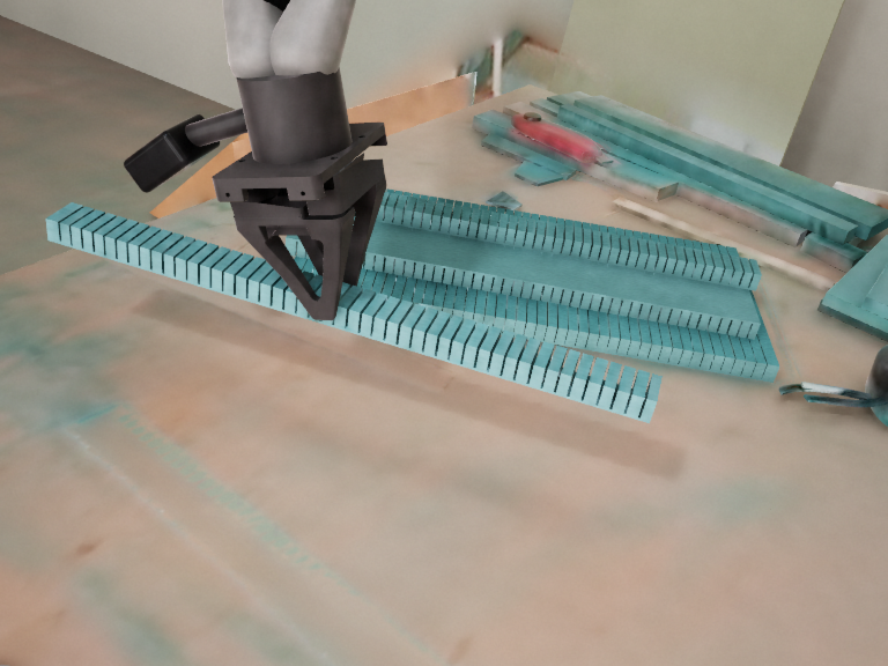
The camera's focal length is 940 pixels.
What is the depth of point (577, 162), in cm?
107.0
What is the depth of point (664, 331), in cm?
76.7
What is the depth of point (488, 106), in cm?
121.8
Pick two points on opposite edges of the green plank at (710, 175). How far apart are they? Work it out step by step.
Real size ≈ 38.1 cm
Opposite edges: (558, 110), (853, 236)
Size in pixels = √((853 − 558)² + (236 − 110)²) = 321 px
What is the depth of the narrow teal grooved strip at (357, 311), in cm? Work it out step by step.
Real size ≈ 39.4 cm
Opposite edges: (46, 220), (657, 400)
Size in pixels = √((657 − 46)² + (400 − 220)²) = 637 px
Distance = focal length × real size / size in pixels = 940 × 39.4 / 637 = 58.1 cm
